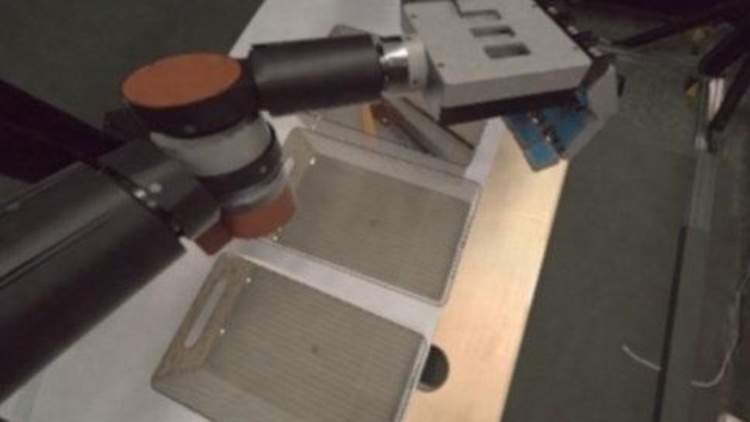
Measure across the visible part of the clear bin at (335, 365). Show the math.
Physical span ~ 27.6 cm
Edge pixels: (181, 324), (402, 417)
Apparent span = sqrt((402 - 181)**2 + (417 - 324)**2) = 240 px
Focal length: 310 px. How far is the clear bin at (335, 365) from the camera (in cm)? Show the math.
Distance from the camera = focal length * physical span / apparent span = 310 * 27.6 / 240 = 35.6 cm
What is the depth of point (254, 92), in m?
0.20
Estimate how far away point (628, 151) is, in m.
1.18
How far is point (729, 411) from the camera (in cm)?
92.0
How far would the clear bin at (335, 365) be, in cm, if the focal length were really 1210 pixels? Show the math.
Distance from the camera = focal length * physical span / apparent span = 1210 * 27.6 / 240 = 139.2 cm
